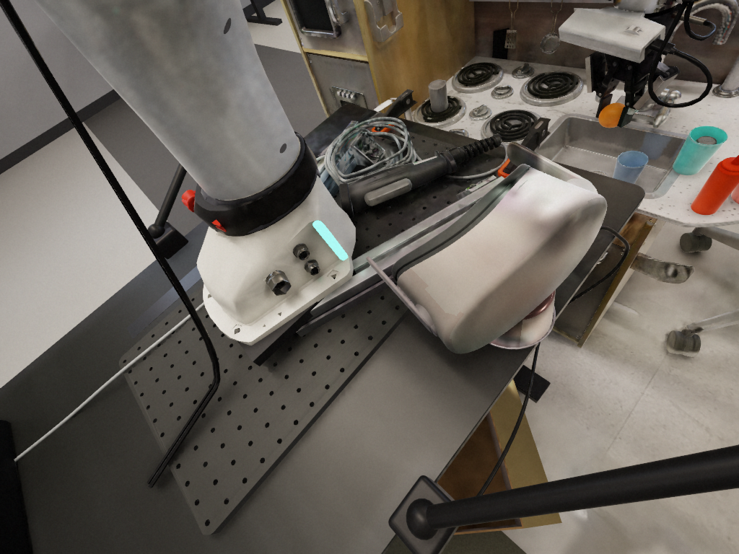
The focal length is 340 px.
Prompt: the camera and the grey chair seen at (690, 348) less than 40cm apart? Reply YES or NO.
Response: NO

Prompt: the camera and the headset seen at (535, 231) less than 40cm apart? Reply YES or NO.
Response: YES

Prompt: the camera and the teal cup seen at (691, 161) less than 40cm apart? Reply YES or NO.
Response: NO

Prompt: the camera and the dark grey cylindrical handle seen at (398, 176) less than 26cm apart? Reply YES or NO.
Response: NO

